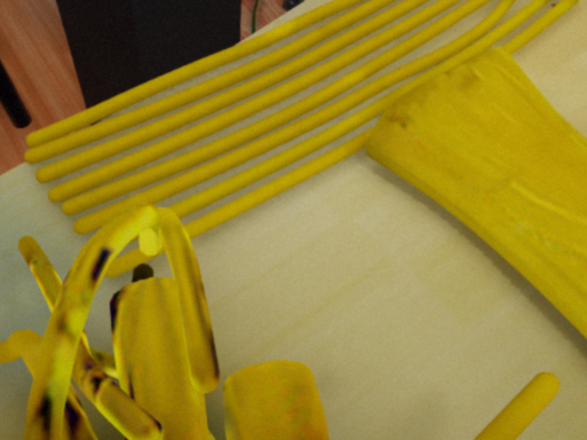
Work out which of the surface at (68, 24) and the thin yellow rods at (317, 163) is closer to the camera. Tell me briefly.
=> The thin yellow rods at (317, 163) is closest.
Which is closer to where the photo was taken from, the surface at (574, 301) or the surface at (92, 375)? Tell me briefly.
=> The surface at (92, 375) is closest.
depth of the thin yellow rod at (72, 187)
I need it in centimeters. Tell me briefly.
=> Around 27.7 centimetres.
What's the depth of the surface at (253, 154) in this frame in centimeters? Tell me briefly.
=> Depth: 29.6 centimetres.
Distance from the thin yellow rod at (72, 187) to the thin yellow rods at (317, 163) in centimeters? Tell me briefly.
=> Around 10.9 centimetres, point to point.
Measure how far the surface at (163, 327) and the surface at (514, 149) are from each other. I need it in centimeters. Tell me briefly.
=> 18.6 centimetres
